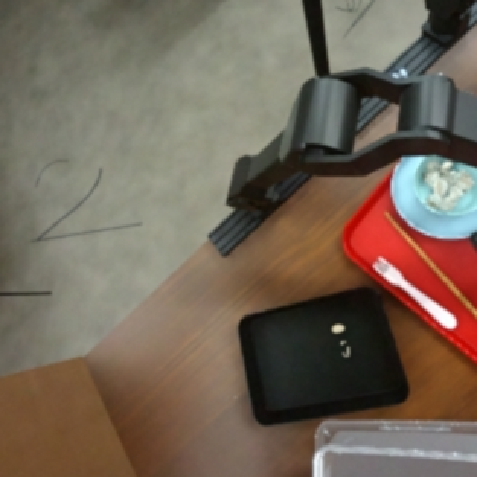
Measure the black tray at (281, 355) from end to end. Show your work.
Actual span ~ 27.3 cm
Edges: (245, 372), (395, 342)
Span in pixels = sqrt((395 - 245)**2 + (372 - 342)**2) = 153 px
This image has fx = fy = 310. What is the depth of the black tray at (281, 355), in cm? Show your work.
Distance from the camera = focal length * actual span / span in pixels = 310 * 27.3 / 153 = 55.3 cm
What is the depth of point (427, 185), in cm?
55.8
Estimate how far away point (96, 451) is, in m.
0.576
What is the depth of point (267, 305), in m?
0.606
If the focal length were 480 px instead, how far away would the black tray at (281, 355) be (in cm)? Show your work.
Distance from the camera = focal length * actual span / span in pixels = 480 * 27.3 / 153 = 85.6 cm
